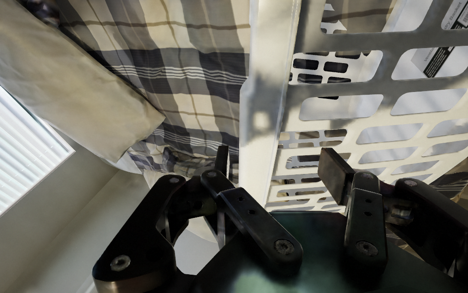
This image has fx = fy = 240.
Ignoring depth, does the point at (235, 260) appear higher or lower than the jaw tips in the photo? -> The point at (235, 260) is lower in the photo.
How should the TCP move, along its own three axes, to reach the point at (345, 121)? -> Shift 6.1 cm to the right, 1.7 cm up and 2.8 cm forward.
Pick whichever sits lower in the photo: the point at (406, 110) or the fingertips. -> The fingertips are lower in the photo.
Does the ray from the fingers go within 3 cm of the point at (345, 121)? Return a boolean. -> False
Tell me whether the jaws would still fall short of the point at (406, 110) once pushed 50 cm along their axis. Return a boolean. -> False
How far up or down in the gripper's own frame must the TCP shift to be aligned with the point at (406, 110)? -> Move the gripper 2.2 cm down.
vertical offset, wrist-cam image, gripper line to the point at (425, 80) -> A correction of 5.0 cm up.
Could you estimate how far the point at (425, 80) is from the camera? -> Approximately 16.8 cm.
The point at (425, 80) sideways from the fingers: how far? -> Approximately 10.7 cm to the right.
